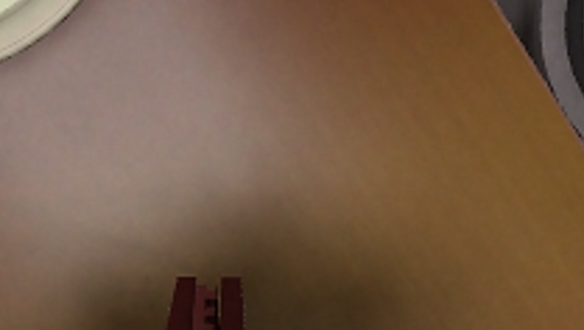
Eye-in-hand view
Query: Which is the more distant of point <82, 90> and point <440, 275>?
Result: Point <440, 275>
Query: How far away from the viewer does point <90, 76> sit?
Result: 236 mm
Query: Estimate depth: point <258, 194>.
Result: 256 mm
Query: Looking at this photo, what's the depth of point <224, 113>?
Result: 249 mm
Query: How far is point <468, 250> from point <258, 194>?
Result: 101 mm
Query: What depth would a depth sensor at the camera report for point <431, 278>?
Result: 276 mm
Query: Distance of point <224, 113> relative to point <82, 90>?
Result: 62 mm
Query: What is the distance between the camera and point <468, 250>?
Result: 278 mm
